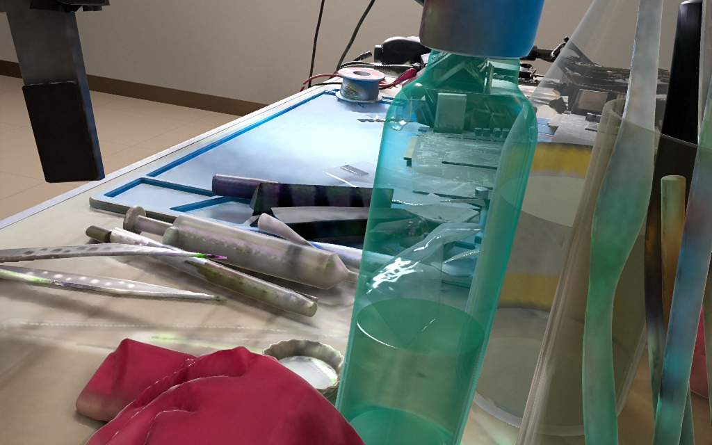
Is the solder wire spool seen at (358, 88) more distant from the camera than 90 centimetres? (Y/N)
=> N
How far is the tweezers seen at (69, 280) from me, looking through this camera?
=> 26.7 centimetres
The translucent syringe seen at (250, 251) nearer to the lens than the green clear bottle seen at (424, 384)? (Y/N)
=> N
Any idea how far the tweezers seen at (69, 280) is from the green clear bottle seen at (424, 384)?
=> 17.6 centimetres
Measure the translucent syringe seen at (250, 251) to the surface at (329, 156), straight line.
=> 21.7 centimetres
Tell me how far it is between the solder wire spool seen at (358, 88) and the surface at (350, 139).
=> 16.2 centimetres
